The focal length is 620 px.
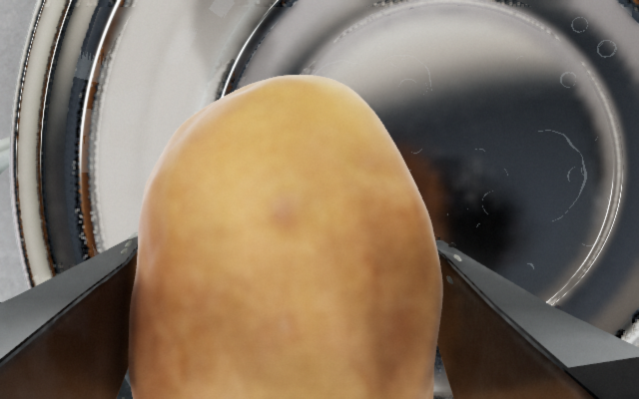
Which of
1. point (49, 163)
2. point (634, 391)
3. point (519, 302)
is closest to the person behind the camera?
point (634, 391)

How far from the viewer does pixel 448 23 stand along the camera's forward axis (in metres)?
0.234

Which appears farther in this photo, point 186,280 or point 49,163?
point 49,163

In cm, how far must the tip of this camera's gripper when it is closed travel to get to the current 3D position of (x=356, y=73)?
12.4

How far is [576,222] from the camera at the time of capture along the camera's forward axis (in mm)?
226

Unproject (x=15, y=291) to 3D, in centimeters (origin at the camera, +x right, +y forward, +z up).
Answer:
(-16.2, 33.0, -4.9)

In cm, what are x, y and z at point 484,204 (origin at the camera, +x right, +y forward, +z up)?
(6.2, 23.1, -0.2)

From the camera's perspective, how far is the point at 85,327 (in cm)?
9.8

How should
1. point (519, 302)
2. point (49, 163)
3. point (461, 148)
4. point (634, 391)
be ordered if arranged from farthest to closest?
point (461, 148) > point (49, 163) > point (519, 302) > point (634, 391)

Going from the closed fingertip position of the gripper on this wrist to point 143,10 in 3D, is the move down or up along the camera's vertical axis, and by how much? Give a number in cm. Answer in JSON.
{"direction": "up", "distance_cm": 7.0}

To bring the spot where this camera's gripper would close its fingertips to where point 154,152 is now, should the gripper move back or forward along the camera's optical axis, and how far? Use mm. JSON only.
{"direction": "forward", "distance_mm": 81}

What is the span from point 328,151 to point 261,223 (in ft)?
0.055

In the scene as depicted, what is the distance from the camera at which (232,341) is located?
0.329 ft

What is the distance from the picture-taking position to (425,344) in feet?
0.363

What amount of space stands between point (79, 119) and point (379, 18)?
12.1 cm

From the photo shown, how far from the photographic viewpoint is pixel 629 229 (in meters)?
0.226

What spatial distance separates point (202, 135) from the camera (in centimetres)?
11.0

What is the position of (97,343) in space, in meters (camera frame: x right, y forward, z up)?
(-0.037, 0.103, -0.024)

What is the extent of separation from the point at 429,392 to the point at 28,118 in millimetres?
132

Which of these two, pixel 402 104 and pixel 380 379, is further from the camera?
pixel 402 104

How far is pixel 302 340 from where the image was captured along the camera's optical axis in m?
0.099

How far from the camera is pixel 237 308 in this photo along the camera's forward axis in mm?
100

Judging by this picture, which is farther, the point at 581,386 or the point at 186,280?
the point at 186,280

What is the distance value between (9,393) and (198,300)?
32 mm

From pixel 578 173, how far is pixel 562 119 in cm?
2.1

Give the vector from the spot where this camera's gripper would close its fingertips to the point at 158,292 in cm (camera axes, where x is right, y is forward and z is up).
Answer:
(-2.1, -3.1, -0.2)

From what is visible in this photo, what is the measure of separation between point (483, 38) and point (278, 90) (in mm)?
144
